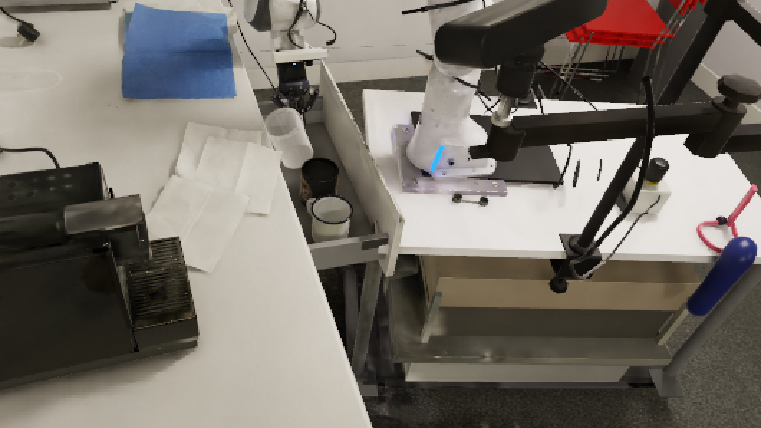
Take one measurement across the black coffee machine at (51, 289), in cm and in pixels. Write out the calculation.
Physical span: about 28.6 cm
Edges: (25, 171), (70, 374)
Span in the image = sqrt((70 - 25)^2 + (374 - 171)^2) = 208 px
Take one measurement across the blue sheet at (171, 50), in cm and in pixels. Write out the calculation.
Physical span: about 25.4 cm
Edges: (123, 50), (231, 50)
Span in the image = 231 - 123 = 108 px
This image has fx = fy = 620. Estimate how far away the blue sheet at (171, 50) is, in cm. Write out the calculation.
Depth = focal length * physical span / span in the image = 620 * 25.4 / 108 = 145.8 cm
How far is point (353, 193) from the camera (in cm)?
150.5
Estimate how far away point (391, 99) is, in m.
1.72
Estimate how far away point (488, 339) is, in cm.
172.1
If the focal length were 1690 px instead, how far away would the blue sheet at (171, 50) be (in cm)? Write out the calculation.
Depth = focal length * physical span / span in the image = 1690 * 25.4 / 108 = 397.5 cm
